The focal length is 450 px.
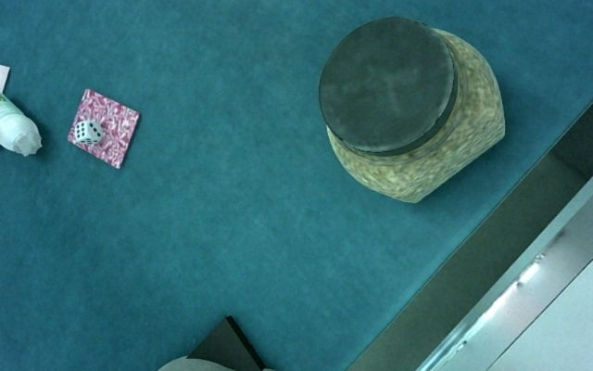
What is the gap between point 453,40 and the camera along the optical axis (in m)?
0.228

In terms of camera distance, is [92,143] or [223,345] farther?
[92,143]

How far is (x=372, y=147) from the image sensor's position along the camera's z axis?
0.673ft

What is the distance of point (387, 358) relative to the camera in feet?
3.266

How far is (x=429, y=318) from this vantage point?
96.5 centimetres

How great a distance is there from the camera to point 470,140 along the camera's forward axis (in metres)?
0.231

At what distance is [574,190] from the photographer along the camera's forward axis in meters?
0.870

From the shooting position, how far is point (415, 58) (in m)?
0.201

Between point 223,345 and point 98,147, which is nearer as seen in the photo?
point 223,345

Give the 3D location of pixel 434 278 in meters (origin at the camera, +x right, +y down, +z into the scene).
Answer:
(0.295, 0.199, 0.970)

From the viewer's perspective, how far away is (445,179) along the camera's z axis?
27.3 centimetres

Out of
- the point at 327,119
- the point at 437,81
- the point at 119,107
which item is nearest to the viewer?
the point at 437,81

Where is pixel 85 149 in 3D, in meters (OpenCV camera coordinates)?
(-0.205, -0.035, 0.440)

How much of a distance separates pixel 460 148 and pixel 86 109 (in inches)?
14.38

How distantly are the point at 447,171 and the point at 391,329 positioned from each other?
82.1 cm

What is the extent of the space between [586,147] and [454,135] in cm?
58.4

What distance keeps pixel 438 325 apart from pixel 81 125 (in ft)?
2.661
